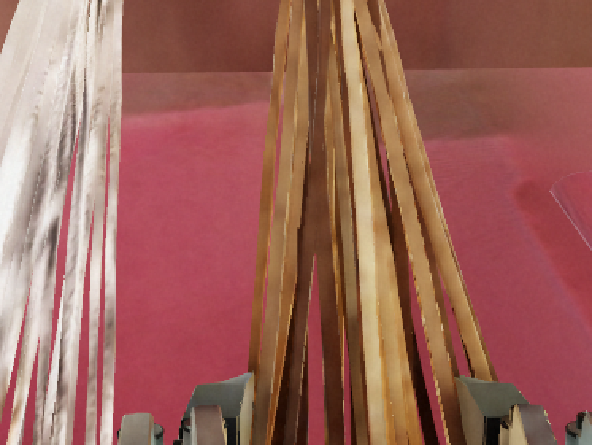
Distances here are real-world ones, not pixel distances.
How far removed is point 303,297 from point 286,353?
0.017m

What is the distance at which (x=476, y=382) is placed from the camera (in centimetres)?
19.8

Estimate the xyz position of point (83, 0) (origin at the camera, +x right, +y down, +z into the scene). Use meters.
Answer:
(-0.092, -0.095, 0.354)

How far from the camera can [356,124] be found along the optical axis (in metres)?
0.271

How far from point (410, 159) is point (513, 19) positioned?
35.0cm

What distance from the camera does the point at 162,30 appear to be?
0.573 meters

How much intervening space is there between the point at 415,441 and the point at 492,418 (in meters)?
0.035

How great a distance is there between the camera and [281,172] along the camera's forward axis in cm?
26.9

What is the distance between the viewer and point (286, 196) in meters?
0.261

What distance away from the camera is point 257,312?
24.7 centimetres

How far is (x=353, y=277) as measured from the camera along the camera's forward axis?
23.7cm

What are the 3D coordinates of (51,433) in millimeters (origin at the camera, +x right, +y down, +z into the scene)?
(-71, 61, 227)

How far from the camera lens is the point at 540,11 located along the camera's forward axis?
57.6 cm

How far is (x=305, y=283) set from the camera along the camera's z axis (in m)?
0.232

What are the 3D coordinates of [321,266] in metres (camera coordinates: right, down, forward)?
(0.008, 0.013, 0.235)
